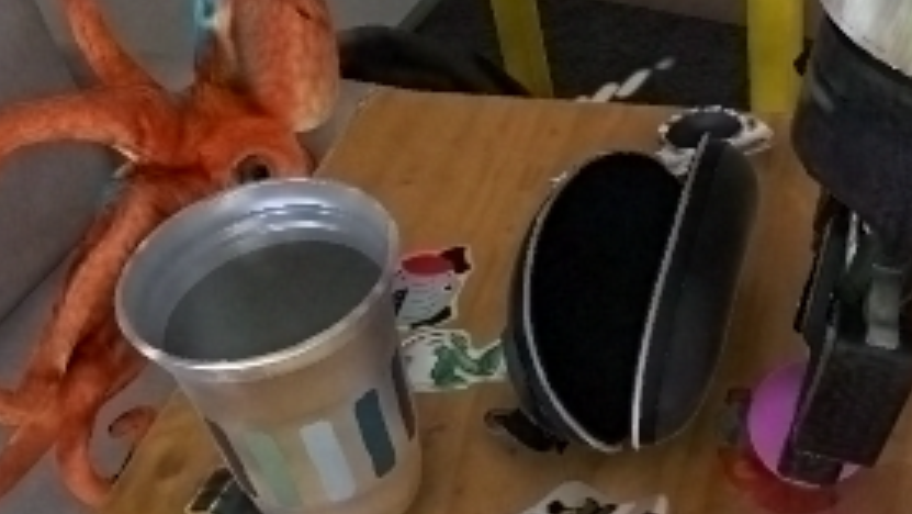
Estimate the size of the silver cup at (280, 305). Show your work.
Real span ≈ 13.6 cm
Endpoints: (201, 201), (418, 484)
Span in the image = √((418 - 201)² + (484 - 201)²) = 357 px
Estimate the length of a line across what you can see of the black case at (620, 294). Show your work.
Real span ≈ 9.4 cm
Endpoints: (513, 267), (730, 322)
Span in the image = √((730 - 513)² + (322 - 267)²) = 224 px
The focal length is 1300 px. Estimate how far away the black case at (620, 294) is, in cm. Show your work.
Depth = focal length · real span / span in the image = 1300 · 9.4 / 224 = 54.6 cm
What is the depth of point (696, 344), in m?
0.50
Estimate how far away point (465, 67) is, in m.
1.57
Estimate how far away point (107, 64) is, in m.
1.36
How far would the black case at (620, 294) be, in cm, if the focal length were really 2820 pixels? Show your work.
Depth = focal length · real span / span in the image = 2820 · 9.4 / 224 = 118.3 cm
